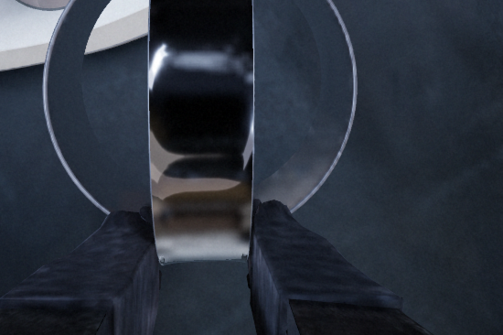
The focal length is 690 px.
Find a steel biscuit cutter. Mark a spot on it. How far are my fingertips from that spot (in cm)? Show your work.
Where the fingertips would meet: at (204, 230), depth ≈ 10.2 cm
Steel biscuit cutter: at (197, 33), depth ≈ 8.3 cm
Forward = object depth - fingertip depth = 8.3 - 10.2 = -1.9 cm
Right of the fingertips ≈ -0.1 cm
Down from the fingertips ≈ -2.5 cm
Total distance = √(forward² + right² + down²) = √((-1.9)² + (-0.1)² + (-2.5)²) = 3.1 cm
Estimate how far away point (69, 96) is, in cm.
14.1
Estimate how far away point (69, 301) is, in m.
0.075
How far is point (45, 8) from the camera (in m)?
0.253
